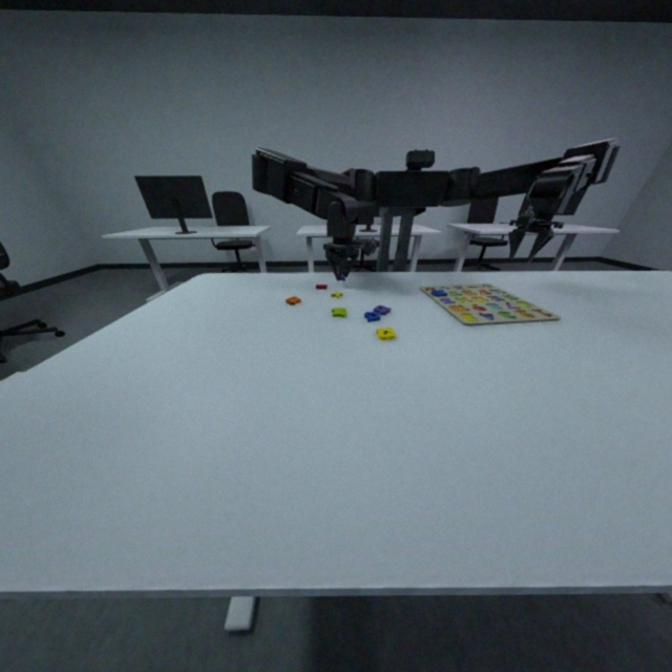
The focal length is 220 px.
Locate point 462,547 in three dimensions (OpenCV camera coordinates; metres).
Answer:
(0.098, 0.163, 0.167)

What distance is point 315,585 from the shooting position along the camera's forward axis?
0.151m

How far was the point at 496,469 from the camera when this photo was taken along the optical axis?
21.4cm

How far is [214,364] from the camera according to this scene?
0.352 m

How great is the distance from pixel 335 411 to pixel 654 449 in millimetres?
344

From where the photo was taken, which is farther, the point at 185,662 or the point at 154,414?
the point at 185,662

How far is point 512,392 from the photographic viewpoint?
300 mm

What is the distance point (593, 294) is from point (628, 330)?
0.226 m

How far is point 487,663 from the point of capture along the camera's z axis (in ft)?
1.857

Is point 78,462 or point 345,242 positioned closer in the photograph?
point 78,462

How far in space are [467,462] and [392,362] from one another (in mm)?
164

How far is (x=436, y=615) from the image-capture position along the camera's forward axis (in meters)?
0.630

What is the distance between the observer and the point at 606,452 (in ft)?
0.751

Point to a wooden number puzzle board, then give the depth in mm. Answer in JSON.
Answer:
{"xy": [494, 303], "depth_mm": 536}

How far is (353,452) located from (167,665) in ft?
3.056

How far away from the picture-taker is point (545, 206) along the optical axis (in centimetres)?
52.9

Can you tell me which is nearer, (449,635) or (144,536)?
(144,536)

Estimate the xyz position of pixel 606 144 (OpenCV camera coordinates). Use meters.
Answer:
(0.696, -0.493, 0.557)
